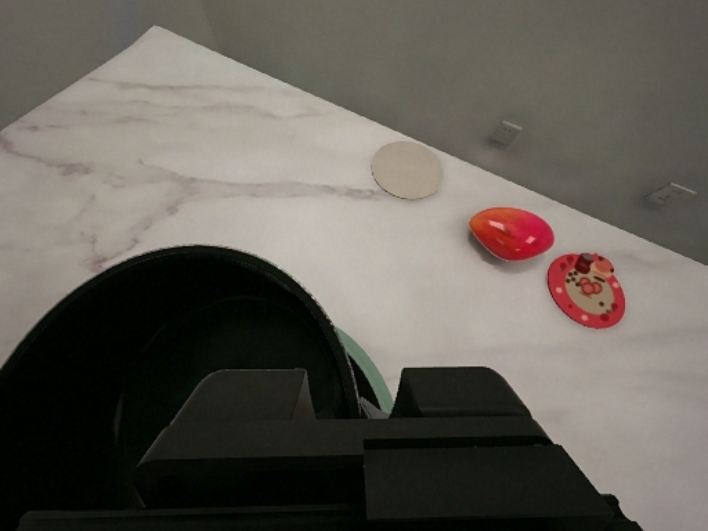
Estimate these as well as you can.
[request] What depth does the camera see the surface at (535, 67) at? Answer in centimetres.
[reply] Somewhere near 81.5 centimetres.
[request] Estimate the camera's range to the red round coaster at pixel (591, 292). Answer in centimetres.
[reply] I'd say 34.2 centimetres.
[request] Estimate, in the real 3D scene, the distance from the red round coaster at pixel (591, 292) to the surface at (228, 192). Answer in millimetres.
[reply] Close to 554 millimetres.
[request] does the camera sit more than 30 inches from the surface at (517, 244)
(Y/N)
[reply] N
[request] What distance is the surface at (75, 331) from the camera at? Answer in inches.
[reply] 5.8 inches, roughly.
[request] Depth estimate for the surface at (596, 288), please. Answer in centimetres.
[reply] It's roughly 34.5 centimetres from the lens.
